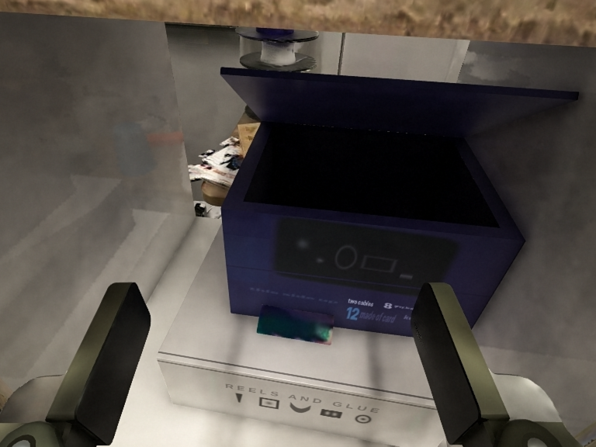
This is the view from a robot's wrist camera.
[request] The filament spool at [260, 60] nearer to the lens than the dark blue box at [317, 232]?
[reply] no
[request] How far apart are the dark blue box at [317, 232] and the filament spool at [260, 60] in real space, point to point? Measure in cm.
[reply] 82.3
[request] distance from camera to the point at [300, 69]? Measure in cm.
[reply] 85.7
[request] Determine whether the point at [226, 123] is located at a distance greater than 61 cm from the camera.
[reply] yes
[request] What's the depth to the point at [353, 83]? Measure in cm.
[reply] 17.8
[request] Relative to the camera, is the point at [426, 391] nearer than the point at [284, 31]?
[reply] yes
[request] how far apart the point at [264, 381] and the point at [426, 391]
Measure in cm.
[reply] 10.8
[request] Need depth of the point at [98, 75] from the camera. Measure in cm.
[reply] 24.6
